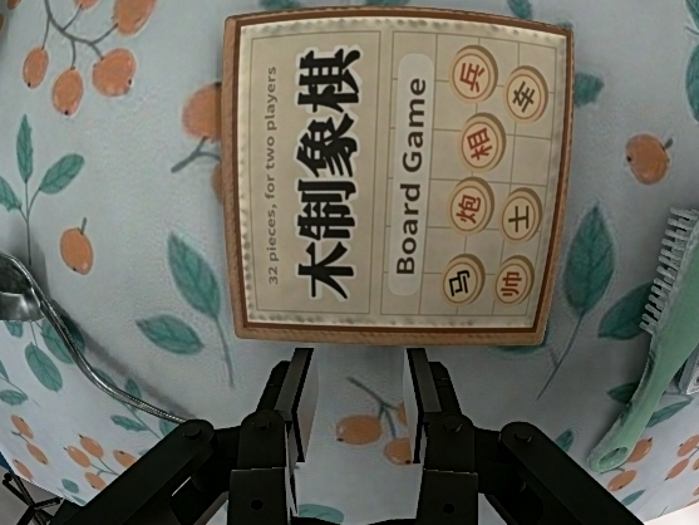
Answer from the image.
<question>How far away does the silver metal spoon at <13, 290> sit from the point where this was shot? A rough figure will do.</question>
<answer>Approx. 6in.</answer>
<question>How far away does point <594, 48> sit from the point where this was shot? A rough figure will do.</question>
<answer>Approx. 4in.</answer>
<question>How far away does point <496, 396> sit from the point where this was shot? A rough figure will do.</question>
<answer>Approx. 6in.</answer>
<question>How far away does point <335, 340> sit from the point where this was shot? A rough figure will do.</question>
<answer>Approx. 5in.</answer>
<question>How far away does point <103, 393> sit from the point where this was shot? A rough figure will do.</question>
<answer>Approx. 7in.</answer>
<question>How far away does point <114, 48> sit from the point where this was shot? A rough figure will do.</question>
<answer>Approx. 5in.</answer>
